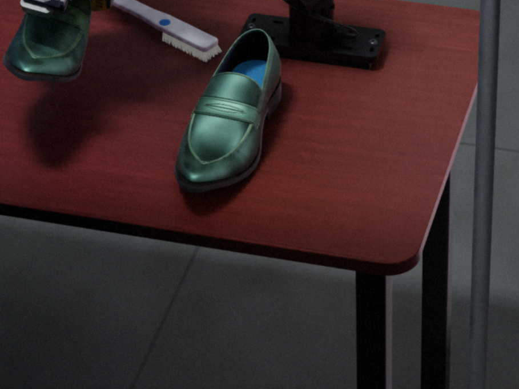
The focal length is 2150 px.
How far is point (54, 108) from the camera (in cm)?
293.7
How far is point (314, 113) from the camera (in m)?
2.91
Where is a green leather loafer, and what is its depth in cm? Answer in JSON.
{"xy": [231, 122], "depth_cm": 280.1}
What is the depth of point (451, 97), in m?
2.93
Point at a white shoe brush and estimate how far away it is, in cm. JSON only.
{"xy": [167, 22], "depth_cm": 305.4}
